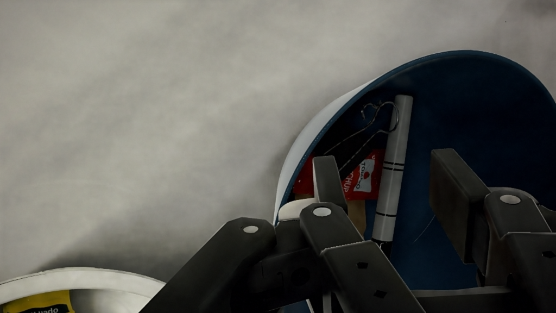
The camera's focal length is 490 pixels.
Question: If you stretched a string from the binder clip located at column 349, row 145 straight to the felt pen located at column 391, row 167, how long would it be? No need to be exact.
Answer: 3cm

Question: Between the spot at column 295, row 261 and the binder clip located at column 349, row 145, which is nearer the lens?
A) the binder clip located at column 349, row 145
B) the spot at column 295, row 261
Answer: B)

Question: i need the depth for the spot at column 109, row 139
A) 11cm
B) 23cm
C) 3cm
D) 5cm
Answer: B)

